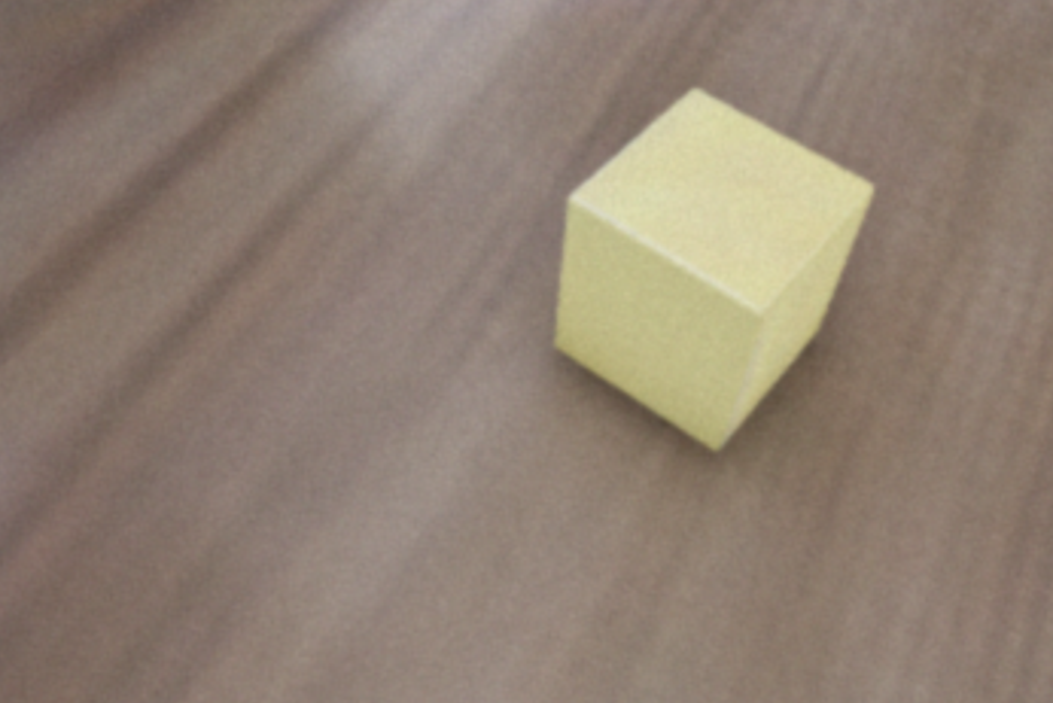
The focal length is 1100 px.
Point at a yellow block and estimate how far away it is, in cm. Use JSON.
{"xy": [674, 223], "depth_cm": 13.5}
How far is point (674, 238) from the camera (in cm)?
13.3
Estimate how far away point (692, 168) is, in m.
0.141
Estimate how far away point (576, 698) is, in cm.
13.1
